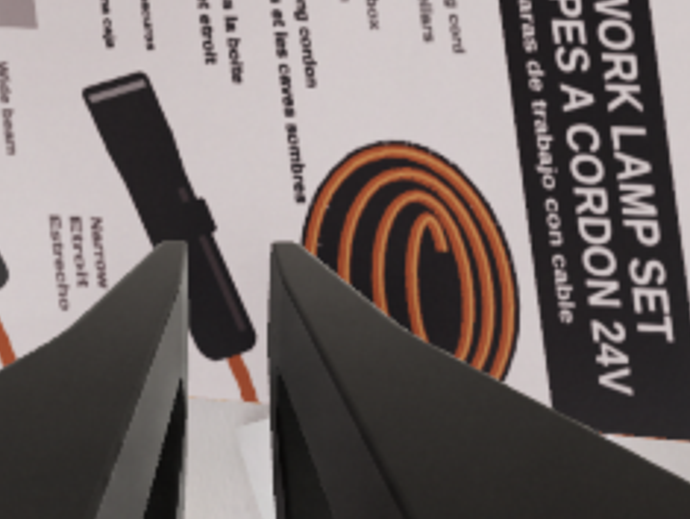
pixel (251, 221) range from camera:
0.139 metres
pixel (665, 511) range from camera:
0.046 metres
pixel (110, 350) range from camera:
0.064 metres
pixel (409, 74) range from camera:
0.141 metres
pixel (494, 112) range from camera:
0.143 metres
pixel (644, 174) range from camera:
0.146 metres
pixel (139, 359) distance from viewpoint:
0.062 metres
